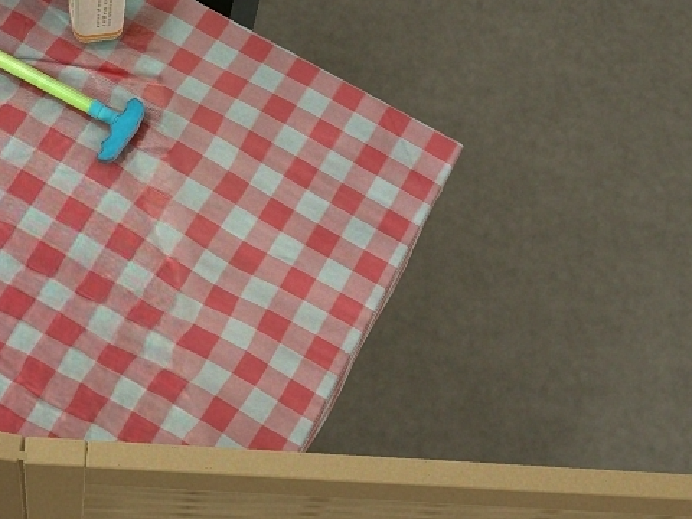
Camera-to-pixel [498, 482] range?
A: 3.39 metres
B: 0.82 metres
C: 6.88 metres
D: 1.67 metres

B: 0.82 metres

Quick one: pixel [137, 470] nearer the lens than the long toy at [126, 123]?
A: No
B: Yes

B: Yes

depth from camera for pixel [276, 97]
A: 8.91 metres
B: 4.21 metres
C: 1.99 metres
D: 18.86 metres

C: 1.99 metres

